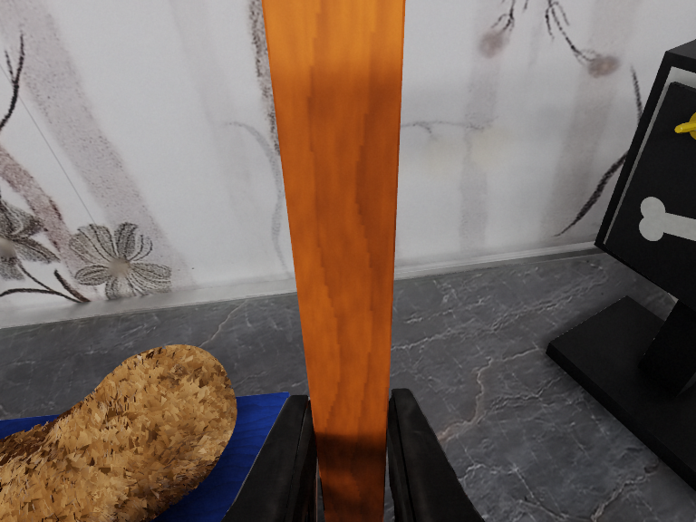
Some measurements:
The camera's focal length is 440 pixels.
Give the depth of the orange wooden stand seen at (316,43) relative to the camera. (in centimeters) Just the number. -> 4.5
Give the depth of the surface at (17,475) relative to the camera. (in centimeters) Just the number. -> 17.5
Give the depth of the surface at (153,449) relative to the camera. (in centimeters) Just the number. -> 18.3
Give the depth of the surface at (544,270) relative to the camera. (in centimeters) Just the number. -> 43.4
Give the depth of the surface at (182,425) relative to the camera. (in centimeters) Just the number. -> 18.8
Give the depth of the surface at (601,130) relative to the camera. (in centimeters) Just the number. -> 41.0
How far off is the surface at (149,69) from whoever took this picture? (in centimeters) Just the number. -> 35.0
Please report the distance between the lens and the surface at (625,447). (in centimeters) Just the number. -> 30.8
